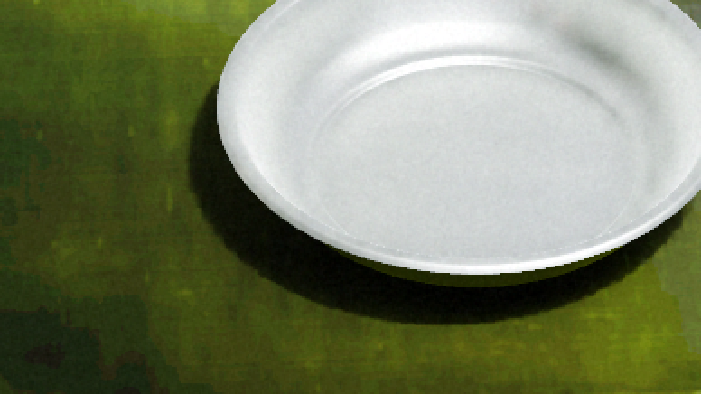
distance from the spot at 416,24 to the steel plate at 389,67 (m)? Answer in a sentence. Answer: The estimated distance from the steel plate at 389,67 to the spot at 416,24 is 0.02 metres.
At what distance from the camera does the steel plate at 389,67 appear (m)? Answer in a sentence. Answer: The steel plate at 389,67 lies at roughly 1.45 metres from the camera.
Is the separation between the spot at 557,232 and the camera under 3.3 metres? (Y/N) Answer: Y
